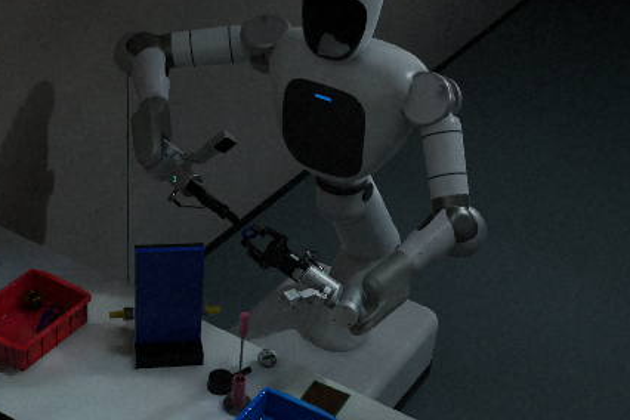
Quick check: the blue rectangular panel at pixel 158,312 wider than 0.071m?
yes
distance from camera to the red box at pixel 6,339?
2.41m
